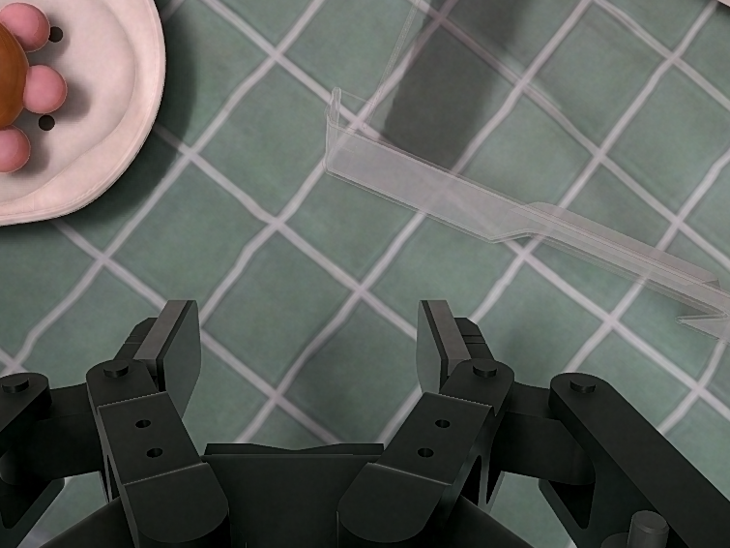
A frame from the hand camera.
[request] camera to point (x=275, y=530) distance pls
Give it in inches. Round it.
[reply] 4 inches
[request] camera to point (x=141, y=288) distance pls
Give it in inches. Round it.
[reply] 9 inches
[request] camera to point (x=31, y=214) distance pls
Give it in inches. Round it.
[reply] 9 inches
[request] camera to point (x=194, y=510) distance pls
Give it in inches. Round it.
[reply] 4 inches
[request] camera to point (x=594, y=396) distance pls
Give it in inches. Round it.
[reply] 5 inches
[request] camera to point (x=87, y=156) distance pls
Give it in inches. Round it.
[reply] 9 inches
[request] Not the pixel distance, the real one: how far is point (x=87, y=156) from point (x=368, y=298)? Give it in inches. Round it.
[reply] 4 inches
